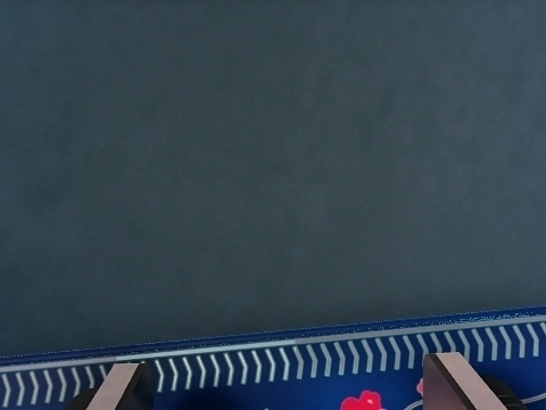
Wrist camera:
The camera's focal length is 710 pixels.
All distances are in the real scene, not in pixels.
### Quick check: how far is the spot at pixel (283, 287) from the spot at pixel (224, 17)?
7.2 centimetres or so.

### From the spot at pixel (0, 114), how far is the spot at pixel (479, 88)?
Around 12.4 centimetres.

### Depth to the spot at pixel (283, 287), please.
I'd say 19.1 centimetres.

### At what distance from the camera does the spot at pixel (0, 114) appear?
18.4 centimetres, roughly.

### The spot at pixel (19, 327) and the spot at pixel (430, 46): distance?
Roughly 13.2 centimetres.

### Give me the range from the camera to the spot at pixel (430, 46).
About 18.0 centimetres from the camera.

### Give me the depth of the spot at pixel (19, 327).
Roughly 19.3 centimetres.

